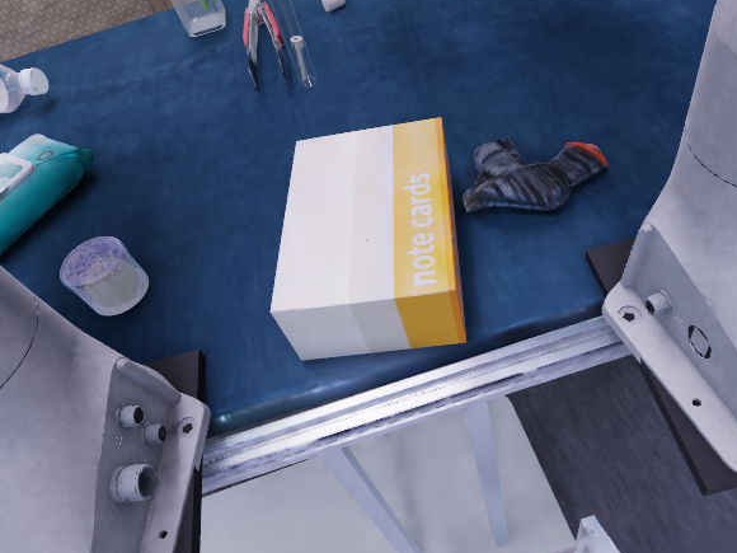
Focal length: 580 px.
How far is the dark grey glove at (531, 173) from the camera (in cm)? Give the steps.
True span: about 10.7 cm
Endpoints: (479, 174), (598, 172)
Span in pixels = sqrt((598 - 479)^2 + (174 - 172)^2) = 119 px
Depth = focal length * true span / span in pixels = 580 * 10.7 / 119 = 52.2 cm
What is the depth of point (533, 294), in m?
0.468
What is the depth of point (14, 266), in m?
0.609
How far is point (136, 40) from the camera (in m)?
0.855
